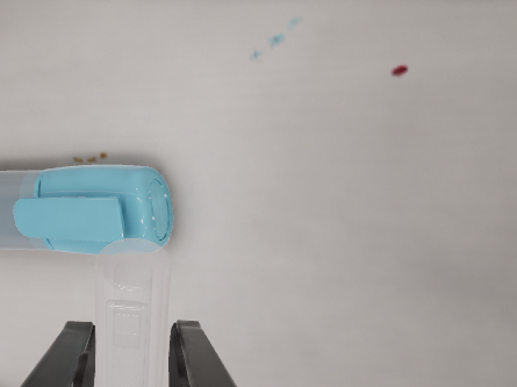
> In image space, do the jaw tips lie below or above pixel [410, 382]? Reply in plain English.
In the frame, the jaw tips are above pixel [410, 382].
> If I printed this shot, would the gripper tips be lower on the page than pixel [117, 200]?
Yes.
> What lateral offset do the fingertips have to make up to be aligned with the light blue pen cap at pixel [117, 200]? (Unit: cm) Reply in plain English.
Roughly 0.8 cm to the left for the light blue pen cap at pixel [117, 200].
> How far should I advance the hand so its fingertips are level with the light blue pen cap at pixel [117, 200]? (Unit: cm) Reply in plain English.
7.1 cm along the approach axis.
